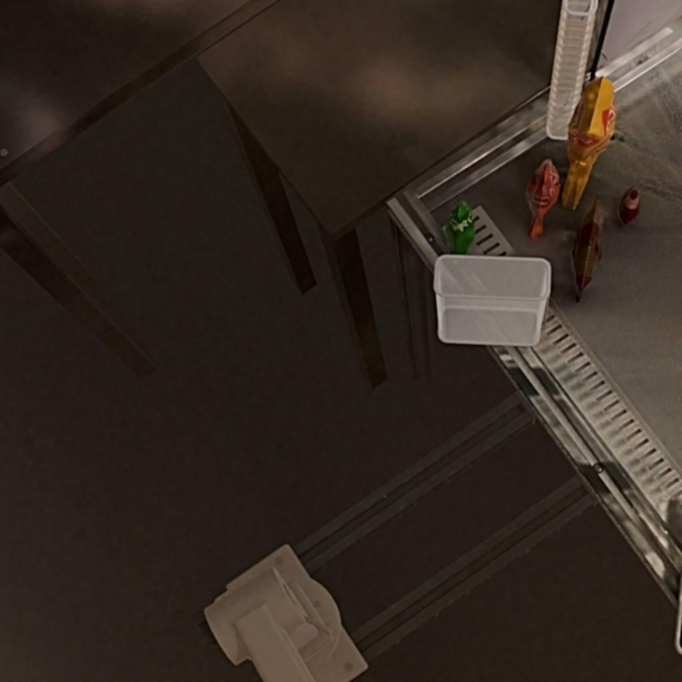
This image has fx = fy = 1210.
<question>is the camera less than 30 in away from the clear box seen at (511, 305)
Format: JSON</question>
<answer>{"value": false}</answer>
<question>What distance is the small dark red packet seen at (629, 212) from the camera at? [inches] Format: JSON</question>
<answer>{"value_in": 45.4}</answer>
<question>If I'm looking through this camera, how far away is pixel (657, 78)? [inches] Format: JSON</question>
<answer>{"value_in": 48.2}</answer>
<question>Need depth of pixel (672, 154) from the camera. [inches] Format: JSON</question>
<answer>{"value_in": 47.3}</answer>
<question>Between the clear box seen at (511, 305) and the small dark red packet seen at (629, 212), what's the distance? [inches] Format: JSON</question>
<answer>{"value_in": 7.7}</answer>
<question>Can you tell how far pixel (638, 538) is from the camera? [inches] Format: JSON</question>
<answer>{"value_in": 43.3}</answer>
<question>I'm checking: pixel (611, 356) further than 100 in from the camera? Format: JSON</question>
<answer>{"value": false}</answer>
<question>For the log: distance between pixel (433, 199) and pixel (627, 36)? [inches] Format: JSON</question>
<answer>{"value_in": 9.9}</answer>
